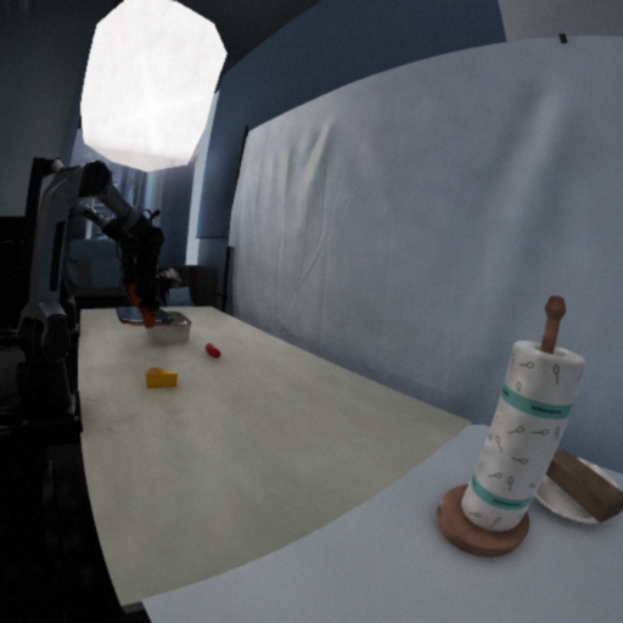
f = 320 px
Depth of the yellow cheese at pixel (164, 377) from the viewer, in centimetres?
~63 centimetres.
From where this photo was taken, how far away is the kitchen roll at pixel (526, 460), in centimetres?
~25 centimetres.
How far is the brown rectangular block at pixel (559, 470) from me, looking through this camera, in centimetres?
~34 centimetres.
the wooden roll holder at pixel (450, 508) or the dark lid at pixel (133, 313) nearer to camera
The wooden roll holder.
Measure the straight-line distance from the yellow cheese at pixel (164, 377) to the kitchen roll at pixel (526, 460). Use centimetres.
~66 centimetres.
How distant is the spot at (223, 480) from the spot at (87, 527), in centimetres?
~80 centimetres.
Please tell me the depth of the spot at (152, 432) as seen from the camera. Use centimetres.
~46 centimetres.
